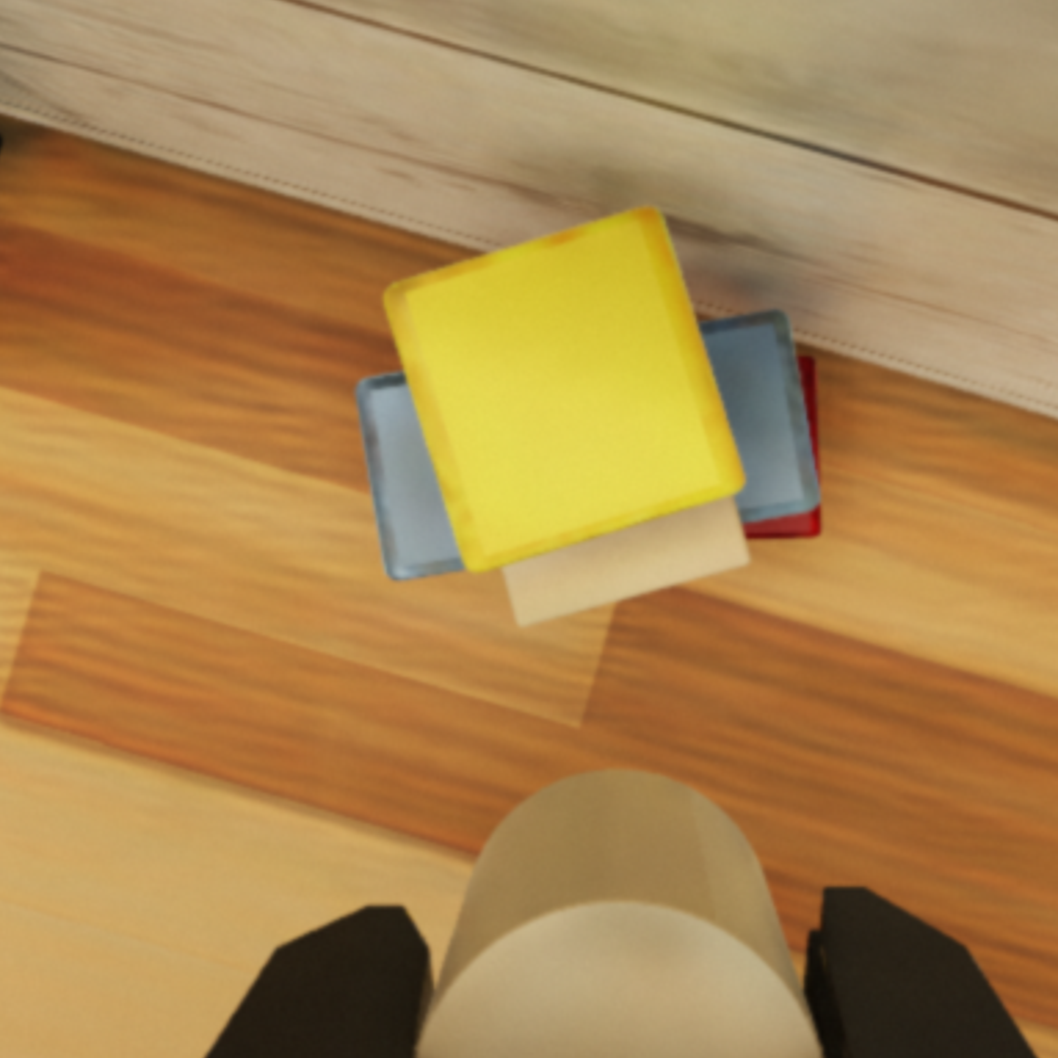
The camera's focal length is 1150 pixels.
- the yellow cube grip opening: 2.8 centimetres
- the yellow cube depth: 11.1 centimetres
